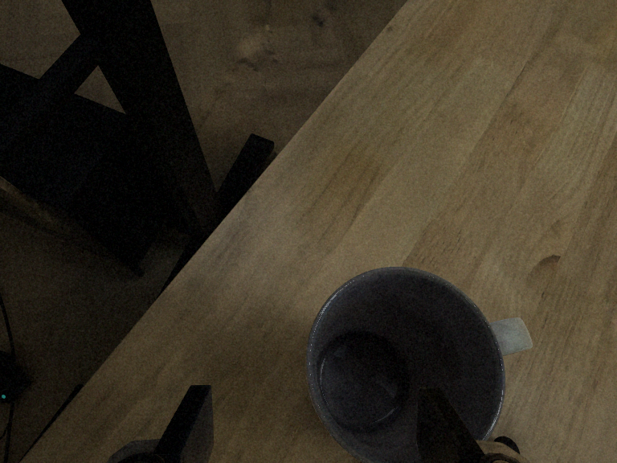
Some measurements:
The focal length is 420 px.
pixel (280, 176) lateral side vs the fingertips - left
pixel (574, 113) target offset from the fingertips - right by 24.7 centimeters, then up by 13.8 centimeters, then forward by 26.7 centimeters
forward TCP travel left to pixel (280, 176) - 21.8 centimeters
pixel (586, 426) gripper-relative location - right by 18.8 centimeters, then down by 9.1 centimeters, then forward by 13.1 centimeters
